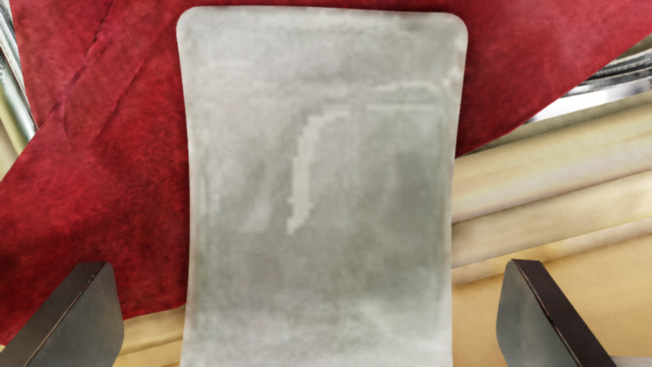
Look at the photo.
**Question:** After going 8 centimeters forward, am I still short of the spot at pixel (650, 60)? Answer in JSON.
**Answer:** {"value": false}

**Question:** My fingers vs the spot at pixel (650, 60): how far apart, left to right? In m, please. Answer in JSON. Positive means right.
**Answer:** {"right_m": 0.104}

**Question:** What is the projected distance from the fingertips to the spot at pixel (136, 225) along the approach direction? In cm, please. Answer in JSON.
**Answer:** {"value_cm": 1.3}

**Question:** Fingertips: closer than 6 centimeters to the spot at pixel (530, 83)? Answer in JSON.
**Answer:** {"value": false}

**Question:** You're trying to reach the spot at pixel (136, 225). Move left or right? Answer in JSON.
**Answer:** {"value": "left"}

